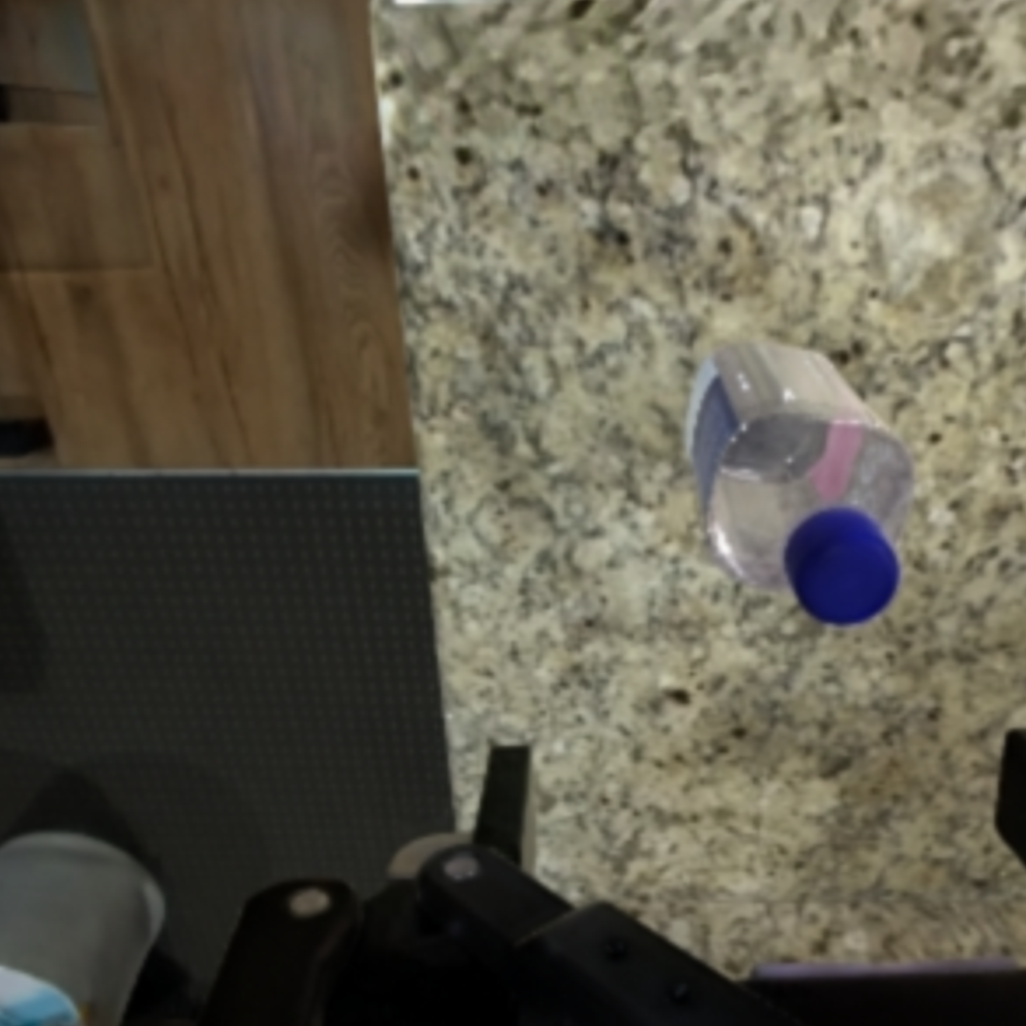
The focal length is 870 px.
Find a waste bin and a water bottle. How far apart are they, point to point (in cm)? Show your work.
Waste bin: at (82, 922), depth: about 151.1 cm
Water bottle: at (817, 453), depth: about 26.8 cm
Difference across the image: about 111.2 cm
Depth difference = 151.1 - 26.8 = 124.3 cm
Distance = sqrt(difference across the image^2 + depth difference^2) = sqrt(111.2^2 + 124.3^2) = 166.8 cm
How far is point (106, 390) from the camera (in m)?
1.26
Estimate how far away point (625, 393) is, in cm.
39.9
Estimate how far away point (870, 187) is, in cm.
35.5
